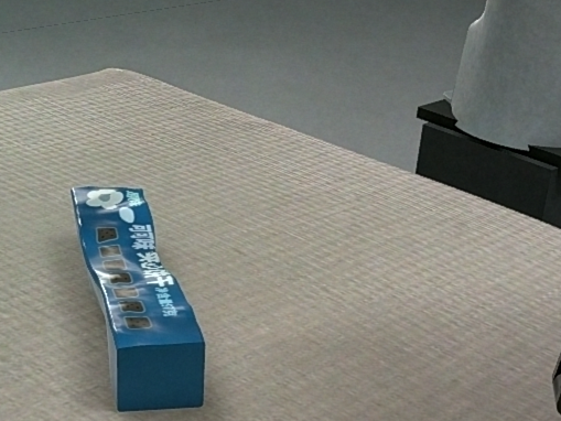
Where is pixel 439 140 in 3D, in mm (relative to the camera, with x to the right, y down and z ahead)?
(148, -65, 1093)

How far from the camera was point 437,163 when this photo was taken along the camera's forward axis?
1.100m

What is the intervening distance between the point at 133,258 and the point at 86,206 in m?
0.070

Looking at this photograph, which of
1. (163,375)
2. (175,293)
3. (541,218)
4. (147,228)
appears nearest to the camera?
(163,375)

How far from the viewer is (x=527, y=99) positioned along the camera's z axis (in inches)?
40.73

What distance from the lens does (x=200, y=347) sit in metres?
0.598

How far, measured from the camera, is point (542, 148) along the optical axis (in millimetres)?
1035

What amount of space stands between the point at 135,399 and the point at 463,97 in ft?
1.896

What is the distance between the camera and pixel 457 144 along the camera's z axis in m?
1.079

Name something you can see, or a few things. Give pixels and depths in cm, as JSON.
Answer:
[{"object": "blue snack package", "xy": [148, 371], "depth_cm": 59.8}]

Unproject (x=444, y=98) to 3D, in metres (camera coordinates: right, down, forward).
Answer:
(0.160, -0.109, 1.145)

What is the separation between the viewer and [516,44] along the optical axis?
1.029 meters

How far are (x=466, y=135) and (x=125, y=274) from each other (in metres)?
0.501

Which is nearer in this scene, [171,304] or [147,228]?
[171,304]

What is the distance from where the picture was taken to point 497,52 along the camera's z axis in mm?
1043

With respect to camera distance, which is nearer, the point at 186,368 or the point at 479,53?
the point at 186,368

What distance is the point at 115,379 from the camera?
1.981ft

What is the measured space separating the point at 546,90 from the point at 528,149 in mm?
53
